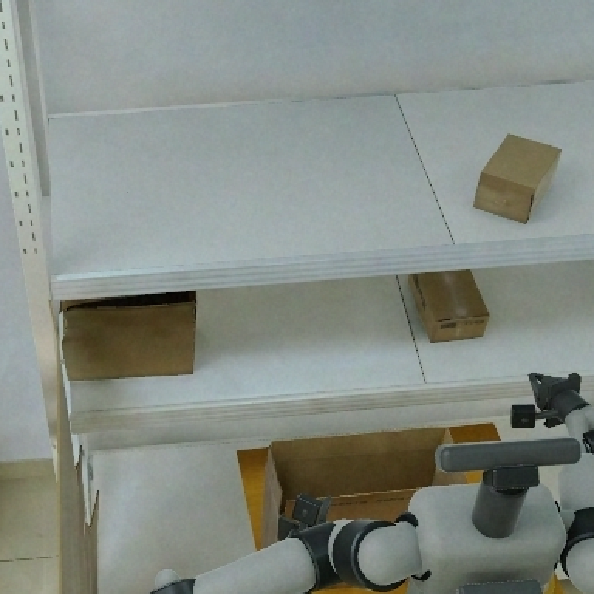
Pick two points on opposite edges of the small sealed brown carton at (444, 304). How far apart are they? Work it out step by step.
True size ≈ 13.0 cm
Edges: (418, 313), (480, 294)
Apparent size = sqrt((480 - 418)^2 + (313 - 294)^2) = 65 px
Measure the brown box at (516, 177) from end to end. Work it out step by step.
True size ≈ 15.5 cm
Edges: (503, 218), (529, 139)
Apparent size = sqrt((529 - 503)^2 + (218 - 139)^2) = 83 px
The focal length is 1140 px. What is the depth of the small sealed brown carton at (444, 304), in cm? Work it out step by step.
Distance = focal length * true size / apparent size = 1140 * 13.0 / 65 = 228.0 cm
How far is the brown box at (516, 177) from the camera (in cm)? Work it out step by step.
Distance = focal length * true size / apparent size = 1140 * 15.5 / 83 = 212.9 cm
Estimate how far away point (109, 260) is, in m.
1.99
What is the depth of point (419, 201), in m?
2.09
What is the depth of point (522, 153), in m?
2.05
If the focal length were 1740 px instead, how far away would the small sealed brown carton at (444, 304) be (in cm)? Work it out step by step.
Distance = focal length * true size / apparent size = 1740 * 13.0 / 65 = 348.0 cm
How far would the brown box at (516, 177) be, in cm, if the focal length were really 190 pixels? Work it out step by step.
Distance = focal length * true size / apparent size = 190 * 15.5 / 83 = 35.5 cm
